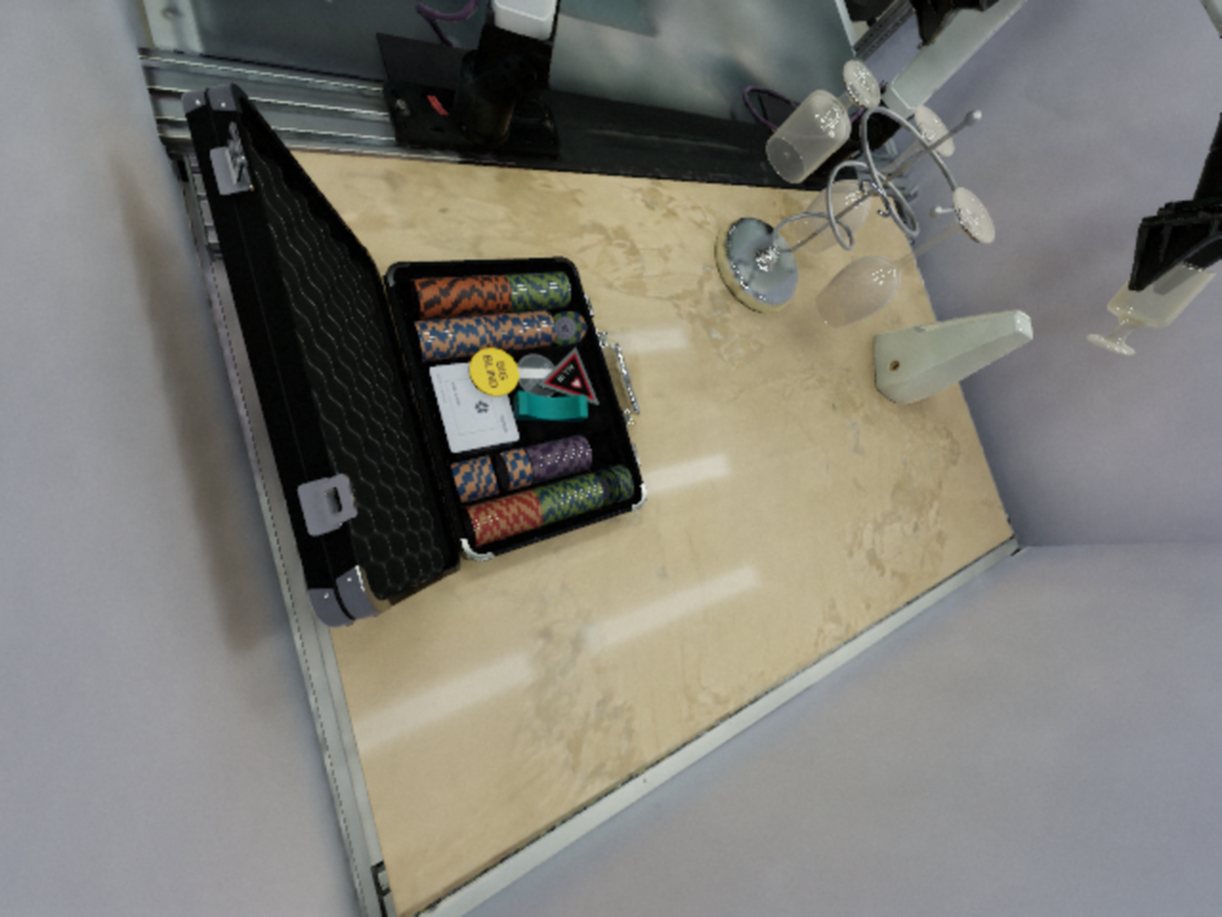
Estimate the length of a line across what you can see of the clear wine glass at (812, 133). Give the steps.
True size: about 6.6 cm
Opposite edges: (792, 113), (832, 153)
Apparent size = sqrt((832 - 792)^2 + (153 - 113)^2) = 57 px
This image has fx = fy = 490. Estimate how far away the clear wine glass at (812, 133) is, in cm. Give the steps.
Depth = focal length * true size / apparent size = 490 * 6.6 / 57 = 56.7 cm
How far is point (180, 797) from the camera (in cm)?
17.0
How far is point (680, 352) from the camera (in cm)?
65.9
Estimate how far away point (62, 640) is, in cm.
12.9
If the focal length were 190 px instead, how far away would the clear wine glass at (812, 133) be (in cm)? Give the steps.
Depth = focal length * true size / apparent size = 190 * 6.6 / 57 = 22.0 cm
